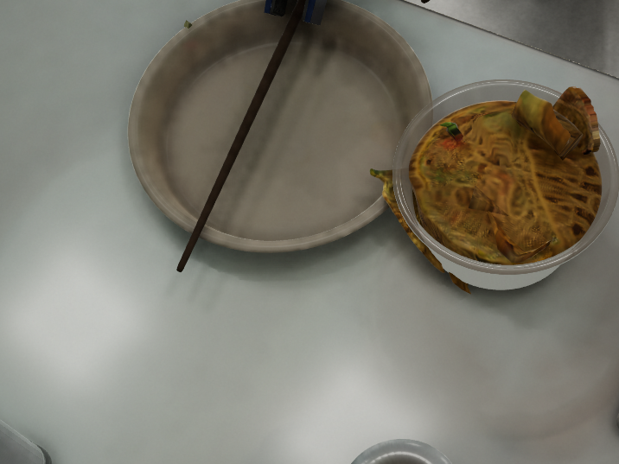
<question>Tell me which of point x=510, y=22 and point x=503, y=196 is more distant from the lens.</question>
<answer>point x=510, y=22</answer>
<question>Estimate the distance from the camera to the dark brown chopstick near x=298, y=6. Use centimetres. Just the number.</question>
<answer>69.2</answer>
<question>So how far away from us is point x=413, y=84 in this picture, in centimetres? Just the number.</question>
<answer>67.0</answer>
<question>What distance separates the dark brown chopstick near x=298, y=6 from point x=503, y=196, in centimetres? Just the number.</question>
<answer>20.2</answer>
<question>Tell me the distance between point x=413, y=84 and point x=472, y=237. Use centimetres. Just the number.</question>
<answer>13.1</answer>
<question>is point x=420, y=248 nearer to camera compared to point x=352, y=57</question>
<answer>Yes.</answer>
